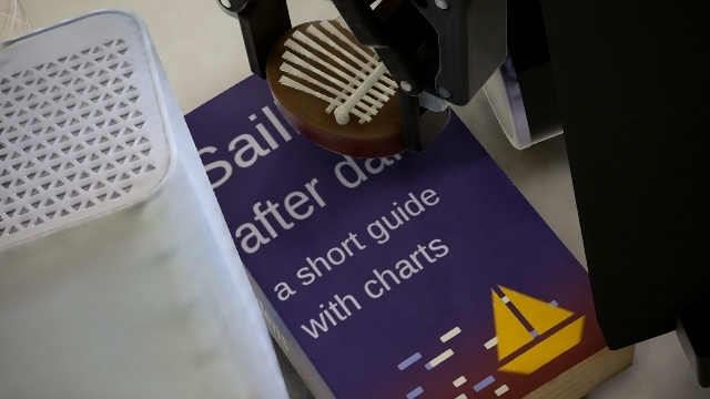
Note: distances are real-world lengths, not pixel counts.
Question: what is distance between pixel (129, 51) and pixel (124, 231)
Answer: 0.075 meters

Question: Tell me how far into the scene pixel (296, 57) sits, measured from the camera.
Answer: 0.748 meters

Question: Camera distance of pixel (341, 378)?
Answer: 0.718 meters

